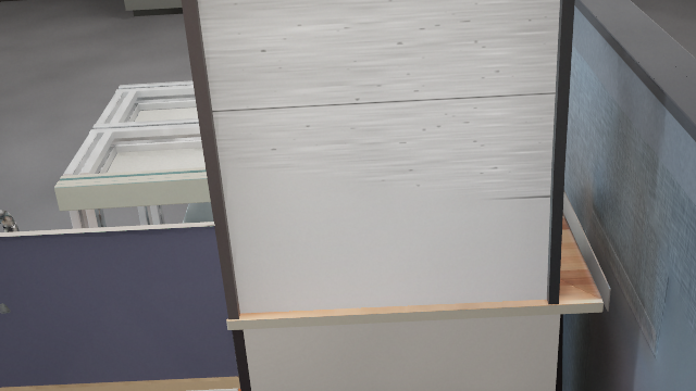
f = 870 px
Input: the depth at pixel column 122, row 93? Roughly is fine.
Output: around 1.6 m
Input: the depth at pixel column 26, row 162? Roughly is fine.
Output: around 2.6 m
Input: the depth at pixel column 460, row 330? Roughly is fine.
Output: around 0.9 m
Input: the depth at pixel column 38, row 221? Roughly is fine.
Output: around 2.3 m
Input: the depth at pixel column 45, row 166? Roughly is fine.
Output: around 2.6 m
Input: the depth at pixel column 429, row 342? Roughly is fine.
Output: around 0.9 m
